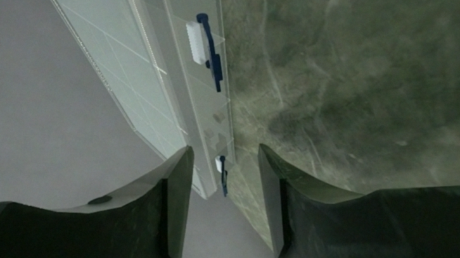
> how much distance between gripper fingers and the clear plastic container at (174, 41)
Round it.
About 3 inches.
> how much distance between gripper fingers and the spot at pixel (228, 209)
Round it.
About 11 inches.
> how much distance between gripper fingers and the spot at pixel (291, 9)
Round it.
About 3 inches.
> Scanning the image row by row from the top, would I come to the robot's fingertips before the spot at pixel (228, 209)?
Yes.
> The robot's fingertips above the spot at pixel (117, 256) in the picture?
Yes.
